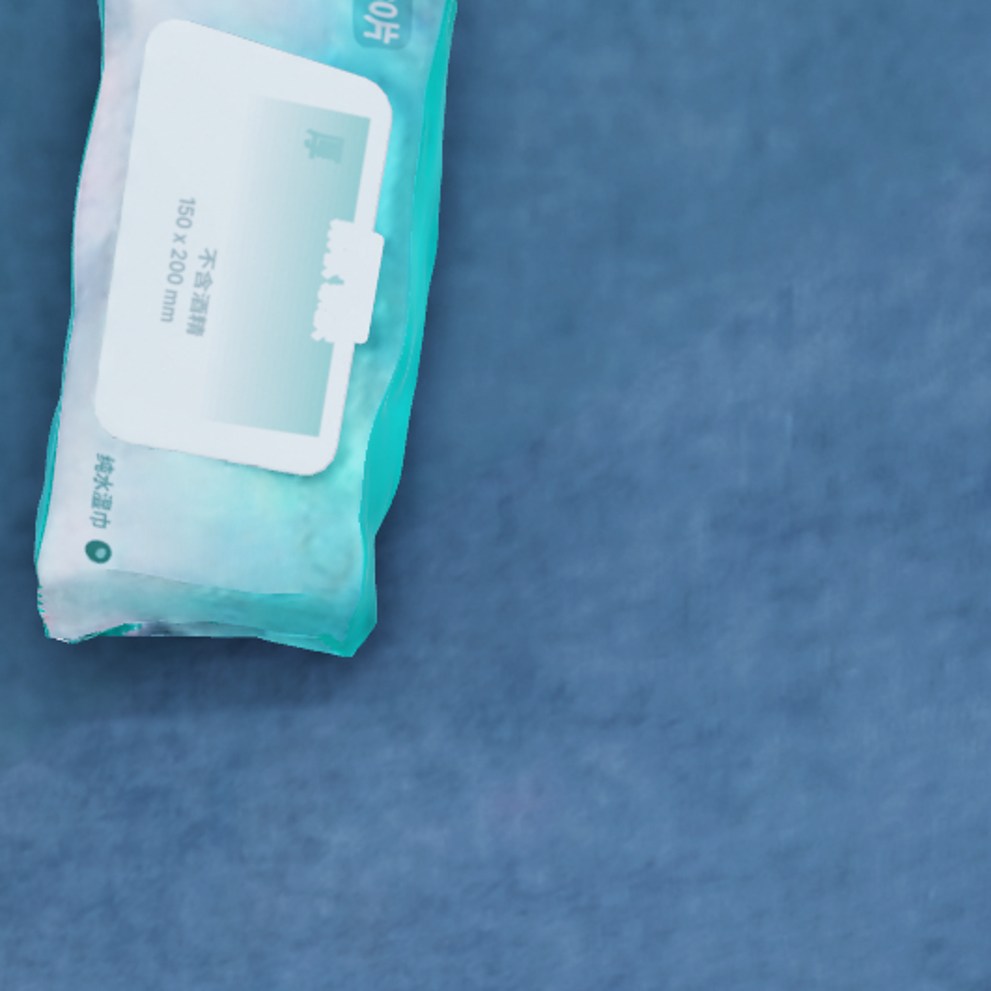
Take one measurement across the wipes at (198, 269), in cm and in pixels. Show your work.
Actual size ≈ 9.9 cm
Edges: (71, 255), (426, 295)
Size in the image = √((426 - 71)² + (295 - 255)²) = 357 px
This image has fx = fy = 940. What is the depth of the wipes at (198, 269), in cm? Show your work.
Depth = focal length × actual size / size in the image = 940 × 9.9 / 357 = 26.1 cm
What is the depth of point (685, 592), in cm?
31.7
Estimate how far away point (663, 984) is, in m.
0.33
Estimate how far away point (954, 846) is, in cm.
33.6
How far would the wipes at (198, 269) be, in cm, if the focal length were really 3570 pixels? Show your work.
Depth = focal length × actual size / size in the image = 3570 × 9.9 / 357 = 99.0 cm
